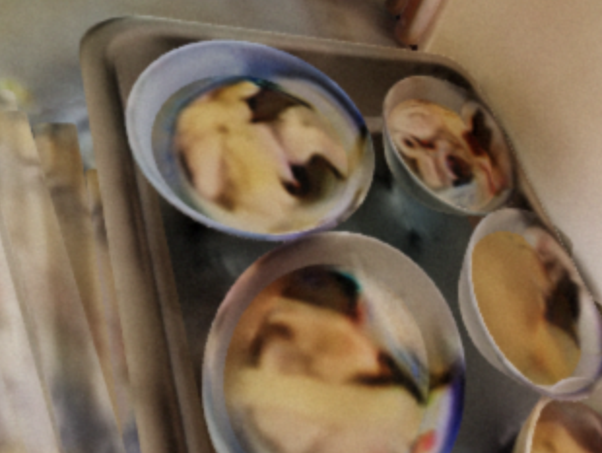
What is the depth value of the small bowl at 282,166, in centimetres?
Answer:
25.5
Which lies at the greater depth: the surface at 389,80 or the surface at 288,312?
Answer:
surface at 389,80
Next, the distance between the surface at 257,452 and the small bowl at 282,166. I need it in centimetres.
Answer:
14.2
